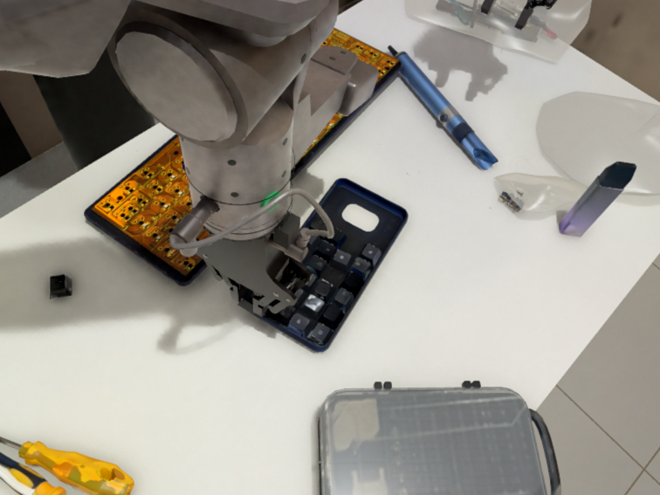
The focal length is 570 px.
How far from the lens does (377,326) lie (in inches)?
19.73

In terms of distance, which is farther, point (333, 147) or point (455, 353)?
point (333, 147)

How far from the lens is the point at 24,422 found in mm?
433

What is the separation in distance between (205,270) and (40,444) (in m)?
0.186

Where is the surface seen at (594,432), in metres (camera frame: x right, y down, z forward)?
(0.568, 0.398, 1.224)

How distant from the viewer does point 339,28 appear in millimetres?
696

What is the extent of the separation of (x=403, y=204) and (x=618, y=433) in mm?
964

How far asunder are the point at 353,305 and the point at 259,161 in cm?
24.7

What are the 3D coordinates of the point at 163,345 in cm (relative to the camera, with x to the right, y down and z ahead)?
(-13.8, 8.1, 47.4)

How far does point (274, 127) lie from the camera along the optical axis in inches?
10.57

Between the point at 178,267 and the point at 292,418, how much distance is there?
0.526 feet

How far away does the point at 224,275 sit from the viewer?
0.438 meters

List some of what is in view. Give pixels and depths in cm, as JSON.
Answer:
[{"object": "small clear plastic bag", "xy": [535, 190], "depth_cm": 56.1}, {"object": "black phone case", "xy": [346, 194], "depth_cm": 56.8}, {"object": "yellow screwdriver", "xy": [88, 470], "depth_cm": 40.2}, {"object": "purple vape pen", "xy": [590, 199], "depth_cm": 51.8}]

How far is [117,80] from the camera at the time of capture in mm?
693

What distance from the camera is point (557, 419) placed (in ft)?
4.039

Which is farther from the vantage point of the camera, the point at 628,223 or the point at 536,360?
the point at 628,223

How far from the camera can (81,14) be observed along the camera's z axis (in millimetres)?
178

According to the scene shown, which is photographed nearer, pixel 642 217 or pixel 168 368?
pixel 168 368
